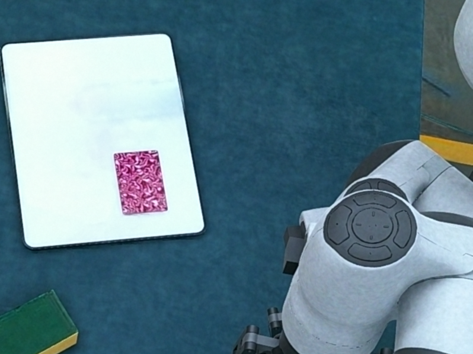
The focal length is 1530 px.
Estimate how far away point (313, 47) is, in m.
2.038
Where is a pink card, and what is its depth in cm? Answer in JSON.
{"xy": [139, 168], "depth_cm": 191.4}
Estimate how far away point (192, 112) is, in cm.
197.1
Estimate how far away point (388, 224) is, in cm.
118.7
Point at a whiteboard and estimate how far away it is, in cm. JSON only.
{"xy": [77, 137], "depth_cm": 192.8}
